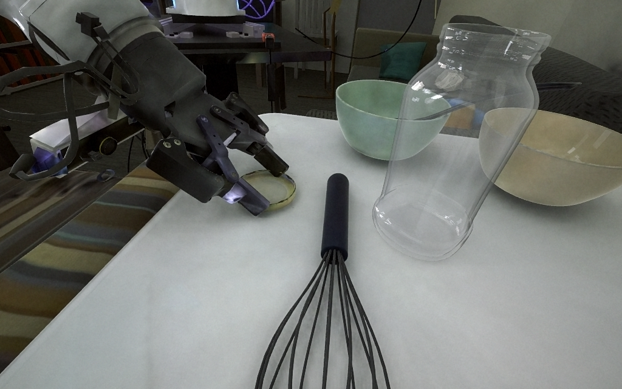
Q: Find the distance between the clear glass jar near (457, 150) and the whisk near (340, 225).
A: Approximately 10.3 centimetres.
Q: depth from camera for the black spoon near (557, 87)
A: Approximately 23.9 centimetres.
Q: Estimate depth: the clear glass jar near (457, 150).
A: Approximately 17.5 centimetres.
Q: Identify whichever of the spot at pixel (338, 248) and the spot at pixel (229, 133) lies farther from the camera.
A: The spot at pixel (229, 133).
